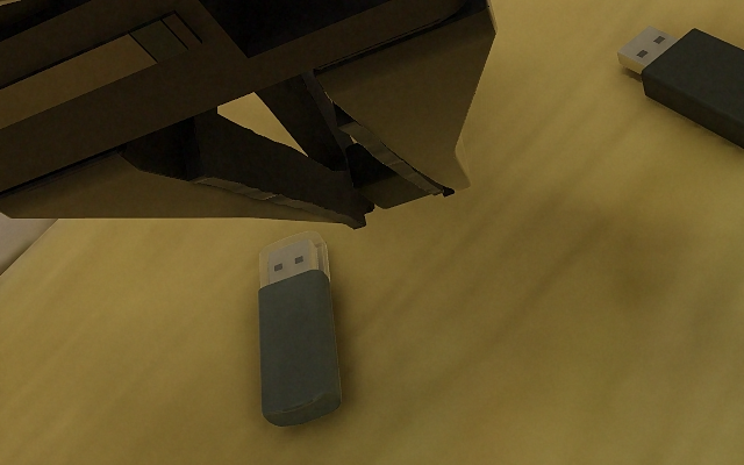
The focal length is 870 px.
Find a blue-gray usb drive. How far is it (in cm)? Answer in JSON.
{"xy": [286, 380], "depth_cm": 20.2}
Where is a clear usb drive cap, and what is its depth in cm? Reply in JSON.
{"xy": [271, 263], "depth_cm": 22.9}
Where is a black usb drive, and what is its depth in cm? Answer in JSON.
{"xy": [700, 76], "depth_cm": 21.0}
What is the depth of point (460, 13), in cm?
9.2
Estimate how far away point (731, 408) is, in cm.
16.8
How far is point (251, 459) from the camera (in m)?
0.204
